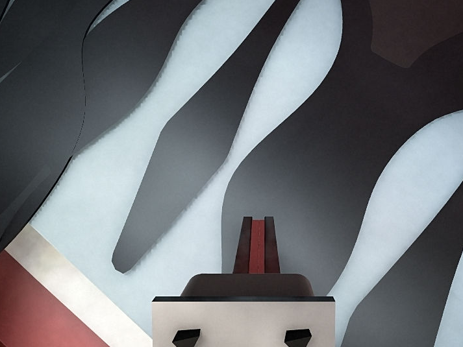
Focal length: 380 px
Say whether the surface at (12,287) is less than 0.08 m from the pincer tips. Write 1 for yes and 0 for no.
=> 0
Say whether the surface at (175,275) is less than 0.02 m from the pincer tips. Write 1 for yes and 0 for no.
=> 0
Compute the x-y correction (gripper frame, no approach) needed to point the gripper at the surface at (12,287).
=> 0.143 m left / 0.062 m down
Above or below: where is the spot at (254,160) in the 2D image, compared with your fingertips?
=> above
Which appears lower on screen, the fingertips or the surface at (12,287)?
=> the surface at (12,287)
